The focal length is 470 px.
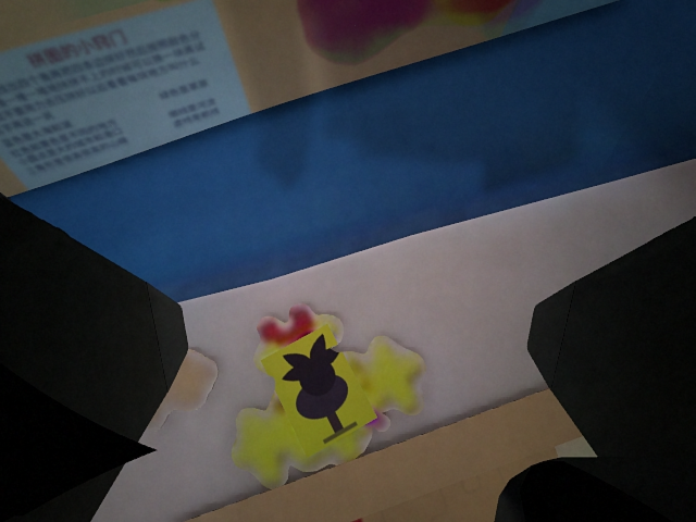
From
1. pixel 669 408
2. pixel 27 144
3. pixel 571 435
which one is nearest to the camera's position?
pixel 669 408

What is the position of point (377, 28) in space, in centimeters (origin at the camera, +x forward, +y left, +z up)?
(18.6, -1.2, 9.1)

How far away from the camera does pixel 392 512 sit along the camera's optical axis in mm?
158

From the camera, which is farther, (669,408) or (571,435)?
(571,435)

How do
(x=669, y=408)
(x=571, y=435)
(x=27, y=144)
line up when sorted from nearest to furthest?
(x=669, y=408)
(x=571, y=435)
(x=27, y=144)

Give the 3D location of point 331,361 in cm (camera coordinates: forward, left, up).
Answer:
(17.3, 0.6, -3.7)

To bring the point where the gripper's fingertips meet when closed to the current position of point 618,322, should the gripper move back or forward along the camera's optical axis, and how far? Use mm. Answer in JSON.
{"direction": "back", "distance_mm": 29}

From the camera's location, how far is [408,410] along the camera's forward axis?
0.17m

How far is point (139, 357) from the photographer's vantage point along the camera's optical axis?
8.3 centimetres

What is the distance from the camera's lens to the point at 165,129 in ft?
0.64

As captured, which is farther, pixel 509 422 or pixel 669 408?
pixel 509 422

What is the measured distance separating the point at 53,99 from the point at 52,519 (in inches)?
6.36

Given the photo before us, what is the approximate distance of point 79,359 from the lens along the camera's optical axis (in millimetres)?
66

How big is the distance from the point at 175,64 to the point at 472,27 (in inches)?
4.77

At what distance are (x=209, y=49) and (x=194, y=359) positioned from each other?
0.11 meters

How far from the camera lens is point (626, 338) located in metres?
0.07

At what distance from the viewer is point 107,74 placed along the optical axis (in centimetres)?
17.1

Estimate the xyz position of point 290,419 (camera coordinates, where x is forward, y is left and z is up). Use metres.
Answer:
(0.168, 0.020, -0.056)

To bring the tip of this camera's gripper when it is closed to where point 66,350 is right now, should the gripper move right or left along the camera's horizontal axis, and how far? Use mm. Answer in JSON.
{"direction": "left", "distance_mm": 39}

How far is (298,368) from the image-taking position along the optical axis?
173 mm

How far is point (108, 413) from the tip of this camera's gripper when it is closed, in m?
0.05

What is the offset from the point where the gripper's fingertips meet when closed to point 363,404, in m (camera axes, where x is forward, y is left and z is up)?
(0.066, -0.004, -0.043)

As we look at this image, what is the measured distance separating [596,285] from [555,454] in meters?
0.11

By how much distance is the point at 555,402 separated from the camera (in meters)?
0.17

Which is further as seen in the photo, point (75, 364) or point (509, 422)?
point (509, 422)

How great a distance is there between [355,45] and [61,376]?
0.17 metres

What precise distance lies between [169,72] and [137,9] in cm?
2.3
